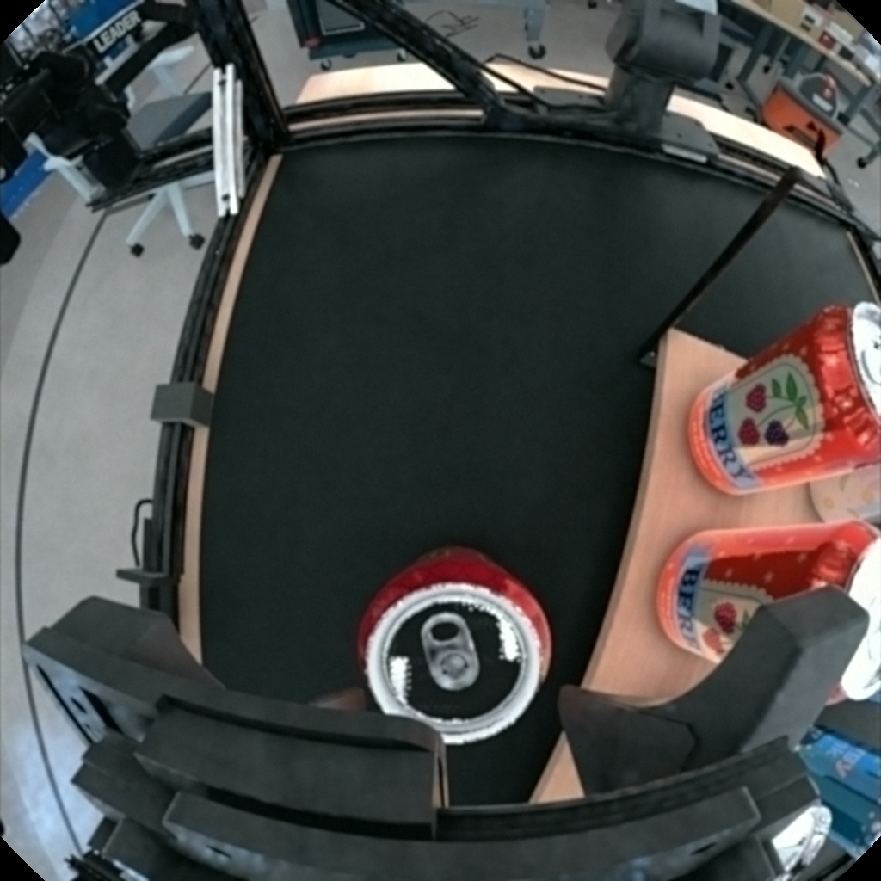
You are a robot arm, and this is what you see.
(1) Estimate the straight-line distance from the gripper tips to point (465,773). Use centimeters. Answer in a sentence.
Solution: Measured at the fingertips, my distance to point (465,773) is 13.8 cm.
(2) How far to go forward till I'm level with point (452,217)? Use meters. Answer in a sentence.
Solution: Only counting the approach direction, point (452,217) is forward of the fingertip plane by 0.219 m.
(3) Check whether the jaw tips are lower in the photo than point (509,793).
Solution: No.
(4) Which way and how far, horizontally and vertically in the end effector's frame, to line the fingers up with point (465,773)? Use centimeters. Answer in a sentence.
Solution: The alignment correction needed for point (465,773) in gripper coordinates is 0.6 cm right and 13.2 cm down.
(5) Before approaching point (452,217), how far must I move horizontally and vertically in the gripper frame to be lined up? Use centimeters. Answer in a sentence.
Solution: In the tool frame, pointing the fingers straight at point (452,217) calls for a shift of 0.7 cm left and 22.6 cm up.
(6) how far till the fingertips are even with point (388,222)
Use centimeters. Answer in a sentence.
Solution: The gripper's remaining advance to be level with point (388,222) is 21.8 cm.
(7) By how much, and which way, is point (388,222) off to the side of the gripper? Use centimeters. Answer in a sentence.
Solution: The left/right displacement of point (388,222) relative to the tool tip is 5.7 cm left.
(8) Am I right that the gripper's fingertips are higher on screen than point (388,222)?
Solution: No.
